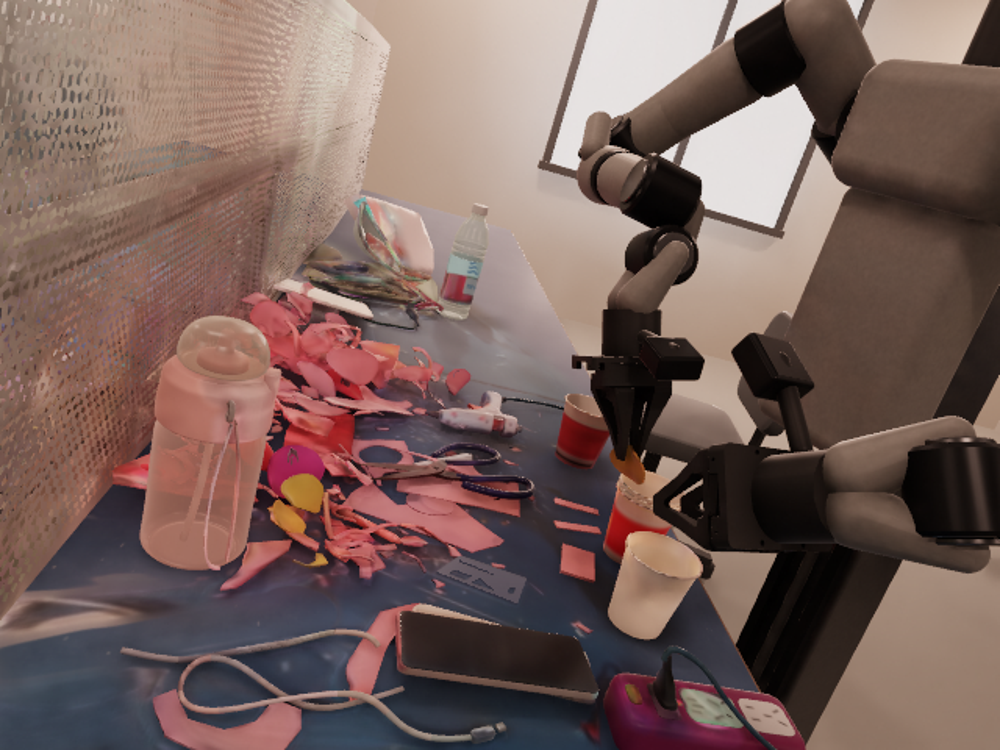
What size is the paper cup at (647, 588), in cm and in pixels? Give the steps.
True size ≈ 9.8 cm
Edges: (625, 632), (672, 539)
Size in pixels = √((672 − 625)² + (632 − 539)²) = 104 px
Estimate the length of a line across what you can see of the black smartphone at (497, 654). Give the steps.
True size ≈ 15.6 cm
Edges: (395, 640), (590, 668)
Size in pixels = √((590 − 395)² + (668 − 640)²) = 197 px
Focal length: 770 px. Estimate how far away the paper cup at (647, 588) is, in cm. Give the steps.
Distance from the camera = focal length × true size ÷ size in pixels = 770 × 9.8 ÷ 104 = 72.6 cm
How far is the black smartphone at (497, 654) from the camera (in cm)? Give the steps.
Distance from the camera = focal length × true size ÷ size in pixels = 770 × 15.6 ÷ 197 = 61.0 cm
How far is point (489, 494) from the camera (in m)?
0.857
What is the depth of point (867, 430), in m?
0.804
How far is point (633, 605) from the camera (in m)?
0.691
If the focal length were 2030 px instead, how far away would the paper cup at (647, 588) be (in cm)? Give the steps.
Distance from the camera = focal length × true size ÷ size in pixels = 2030 × 9.8 ÷ 104 = 191.3 cm
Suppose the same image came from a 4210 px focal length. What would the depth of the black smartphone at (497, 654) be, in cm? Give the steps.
Distance from the camera = focal length × true size ÷ size in pixels = 4210 × 15.6 ÷ 197 = 333.4 cm
